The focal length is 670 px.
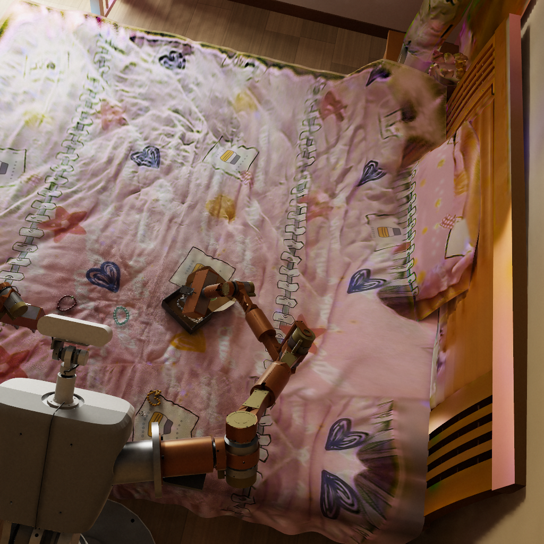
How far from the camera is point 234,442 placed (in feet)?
4.978

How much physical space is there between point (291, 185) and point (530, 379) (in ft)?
4.195

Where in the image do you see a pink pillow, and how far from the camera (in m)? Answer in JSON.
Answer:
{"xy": [445, 205], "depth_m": 2.468}

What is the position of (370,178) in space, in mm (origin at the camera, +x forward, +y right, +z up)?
(2787, 406, 386)

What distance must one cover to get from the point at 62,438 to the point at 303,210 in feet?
4.895

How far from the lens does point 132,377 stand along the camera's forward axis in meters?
2.223

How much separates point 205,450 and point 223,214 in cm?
127.8

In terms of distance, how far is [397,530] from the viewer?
211.7 cm

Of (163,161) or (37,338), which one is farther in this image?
(163,161)

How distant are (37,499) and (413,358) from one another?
1378 mm

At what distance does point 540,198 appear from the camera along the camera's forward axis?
2066 millimetres

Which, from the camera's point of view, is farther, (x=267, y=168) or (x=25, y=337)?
(x=267, y=168)

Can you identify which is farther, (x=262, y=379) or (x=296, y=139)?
(x=296, y=139)

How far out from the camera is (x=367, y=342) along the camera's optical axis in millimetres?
2388

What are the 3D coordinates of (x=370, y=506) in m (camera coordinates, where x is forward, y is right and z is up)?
(2.100, 0.306, -0.731)

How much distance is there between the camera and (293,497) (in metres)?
2.097

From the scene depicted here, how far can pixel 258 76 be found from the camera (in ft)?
9.898

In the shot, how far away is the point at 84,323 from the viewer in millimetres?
1454
